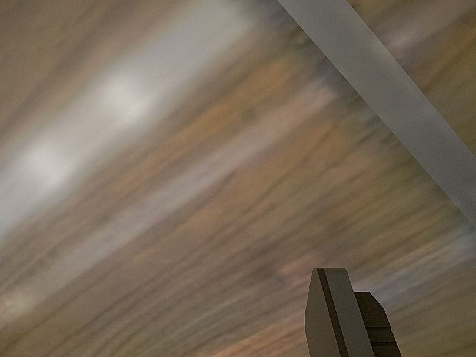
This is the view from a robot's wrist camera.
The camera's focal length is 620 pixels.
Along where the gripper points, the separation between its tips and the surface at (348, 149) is 8.2cm.
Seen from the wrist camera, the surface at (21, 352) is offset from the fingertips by 7.1cm to the left.
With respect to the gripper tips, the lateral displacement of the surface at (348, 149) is 7.5cm to the right.
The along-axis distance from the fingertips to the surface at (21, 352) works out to 10.7cm.
